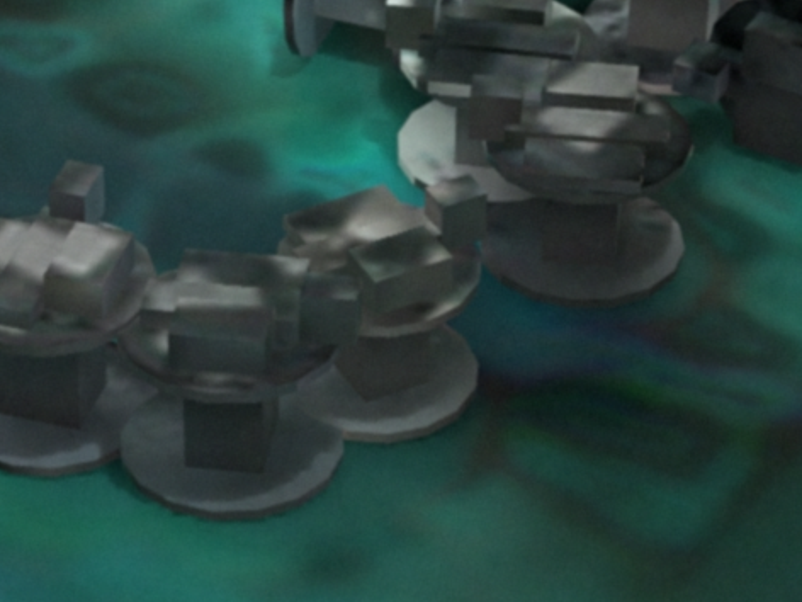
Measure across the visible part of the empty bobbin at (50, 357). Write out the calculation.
Physical size ≈ 3.5 cm
Endpoints: (36, 214), (62, 474)
Size in the image = √((62 - 36)² + (474 - 214)²) = 261 px
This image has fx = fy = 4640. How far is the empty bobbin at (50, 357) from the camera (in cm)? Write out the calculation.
Distance = focal length × physical size / size in the image = 4640 × 3.5 / 261 = 62.2 cm
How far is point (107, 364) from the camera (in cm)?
64.3
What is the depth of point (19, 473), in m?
0.627
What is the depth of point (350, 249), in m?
0.625
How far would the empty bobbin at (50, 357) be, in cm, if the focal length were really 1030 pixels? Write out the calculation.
Distance = focal length × physical size / size in the image = 1030 × 3.5 / 261 = 13.8 cm
